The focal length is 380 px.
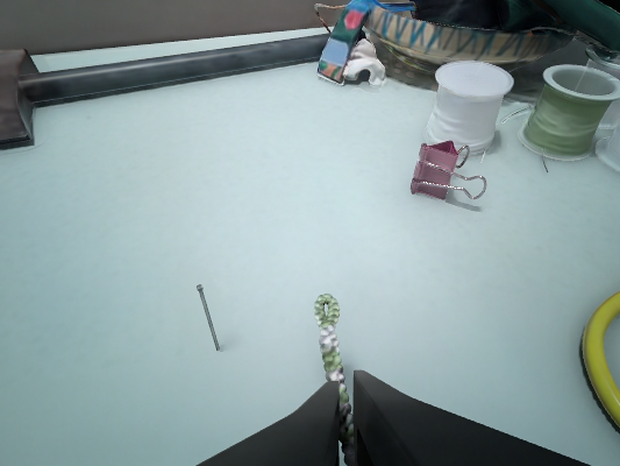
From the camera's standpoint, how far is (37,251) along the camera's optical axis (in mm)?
212

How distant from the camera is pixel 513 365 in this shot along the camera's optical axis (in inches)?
6.19

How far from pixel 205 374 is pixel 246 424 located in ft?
0.091

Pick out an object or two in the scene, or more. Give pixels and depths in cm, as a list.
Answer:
- green thread spool (561,108): 23.4 cm
- hammer (23,83): 30.4 cm
- pink binder clip (427,179): 22.4 cm
- white thread spool (460,84): 23.3 cm

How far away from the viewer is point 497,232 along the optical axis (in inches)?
8.22

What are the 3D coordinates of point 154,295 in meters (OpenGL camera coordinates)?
(-0.075, -0.030, -0.190)

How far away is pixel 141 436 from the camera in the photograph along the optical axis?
0.482 ft

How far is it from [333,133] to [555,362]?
199 mm

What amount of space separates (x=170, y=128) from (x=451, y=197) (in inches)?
8.17

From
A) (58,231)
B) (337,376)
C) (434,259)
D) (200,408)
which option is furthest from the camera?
(58,231)

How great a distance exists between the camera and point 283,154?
10.43 inches

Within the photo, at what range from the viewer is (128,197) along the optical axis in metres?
0.239

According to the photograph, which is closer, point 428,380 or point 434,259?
point 428,380

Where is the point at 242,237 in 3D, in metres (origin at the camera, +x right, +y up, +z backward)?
(-0.037, -0.002, -0.214)

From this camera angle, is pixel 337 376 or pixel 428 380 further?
pixel 428 380

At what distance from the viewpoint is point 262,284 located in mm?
191

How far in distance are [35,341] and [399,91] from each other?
0.976 feet

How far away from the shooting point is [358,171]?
249mm
